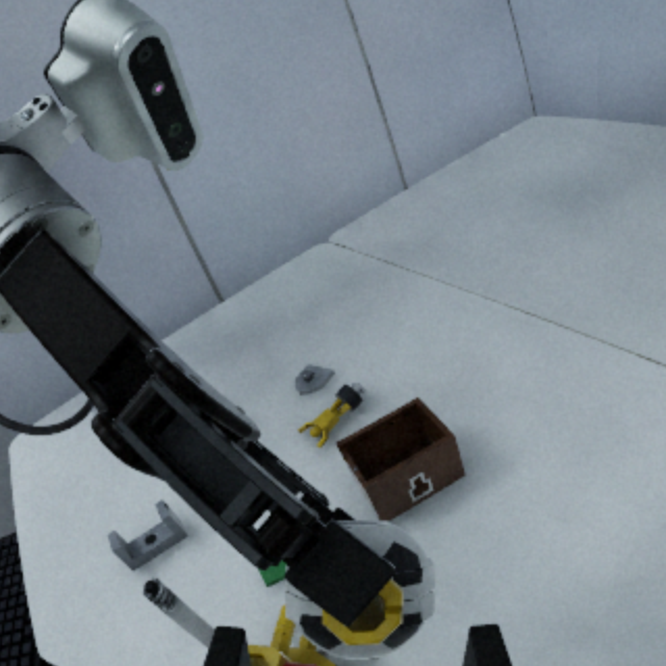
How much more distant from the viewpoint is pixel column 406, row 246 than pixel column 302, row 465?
~28.2 centimeters
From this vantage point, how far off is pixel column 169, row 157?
~24.2 centimeters
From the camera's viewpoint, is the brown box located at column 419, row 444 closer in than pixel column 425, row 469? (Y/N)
N
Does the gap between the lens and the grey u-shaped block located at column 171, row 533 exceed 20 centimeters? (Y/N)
Y
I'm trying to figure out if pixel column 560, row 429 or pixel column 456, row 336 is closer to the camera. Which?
pixel column 560, row 429
